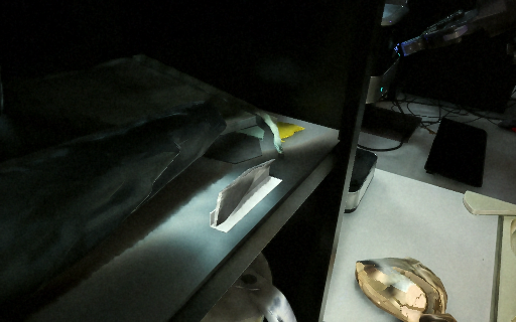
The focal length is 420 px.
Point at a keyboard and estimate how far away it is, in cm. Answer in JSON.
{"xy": [464, 146], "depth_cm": 136.7}
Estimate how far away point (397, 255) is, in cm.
70.8
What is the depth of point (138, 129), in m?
0.223
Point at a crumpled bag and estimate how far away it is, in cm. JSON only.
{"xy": [396, 278], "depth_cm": 58.0}
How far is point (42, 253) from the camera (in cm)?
18.5
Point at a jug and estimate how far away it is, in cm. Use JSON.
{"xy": [261, 298], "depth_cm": 44.3}
